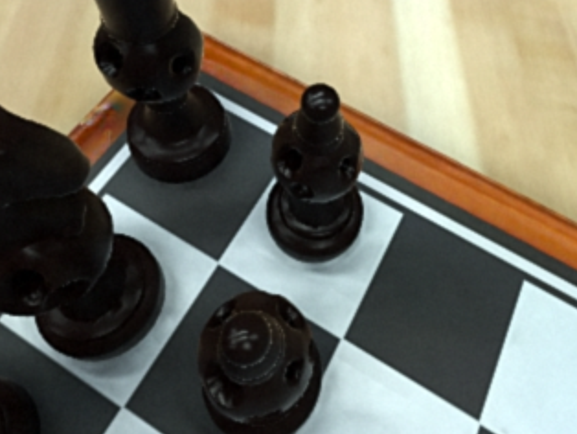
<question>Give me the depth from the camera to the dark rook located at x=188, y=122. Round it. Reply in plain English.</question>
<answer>The dark rook located at x=188, y=122 appears at a camera distance of 15 centimetres.</answer>
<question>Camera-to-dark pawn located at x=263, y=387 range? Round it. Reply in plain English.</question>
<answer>Looking through the camera, the dark pawn located at x=263, y=387 is about 9 centimetres away.</answer>
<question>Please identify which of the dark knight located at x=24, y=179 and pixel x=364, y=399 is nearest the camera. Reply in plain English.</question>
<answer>Checking the dark knight located at x=24, y=179 against pixel x=364, y=399, the one with less depth is the dark knight located at x=24, y=179.</answer>
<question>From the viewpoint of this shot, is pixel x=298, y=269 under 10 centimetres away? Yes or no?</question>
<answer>No</answer>
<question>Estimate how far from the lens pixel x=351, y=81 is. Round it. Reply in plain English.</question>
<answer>Pixel x=351, y=81 is at a depth of 20 centimetres.</answer>
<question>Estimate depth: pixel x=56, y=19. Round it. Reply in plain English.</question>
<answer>The distance from the camera to pixel x=56, y=19 is 21 centimetres.</answer>
